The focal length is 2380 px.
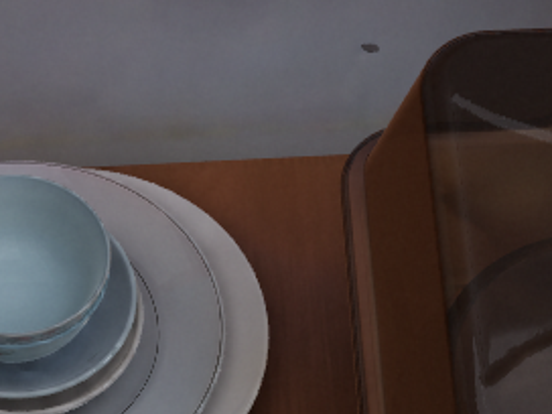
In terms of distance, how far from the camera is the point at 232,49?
5.577 ft

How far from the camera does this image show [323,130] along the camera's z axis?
1.656 m

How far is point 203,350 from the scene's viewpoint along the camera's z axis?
1.468 meters

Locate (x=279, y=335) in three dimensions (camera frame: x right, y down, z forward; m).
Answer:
(0.002, 0.082, 1.508)

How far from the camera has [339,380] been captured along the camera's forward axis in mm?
1488

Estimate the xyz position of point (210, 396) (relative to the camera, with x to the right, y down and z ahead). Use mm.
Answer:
(-40, 115, 1447)

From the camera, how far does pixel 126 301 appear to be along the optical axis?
144.8cm

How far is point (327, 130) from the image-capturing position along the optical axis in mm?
1656

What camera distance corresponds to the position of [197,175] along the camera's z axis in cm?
158.3

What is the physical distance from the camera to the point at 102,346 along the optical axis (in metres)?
1.439

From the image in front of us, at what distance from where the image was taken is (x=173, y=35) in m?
1.708

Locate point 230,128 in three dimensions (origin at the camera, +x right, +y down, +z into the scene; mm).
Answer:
(-32, -54, 1657)
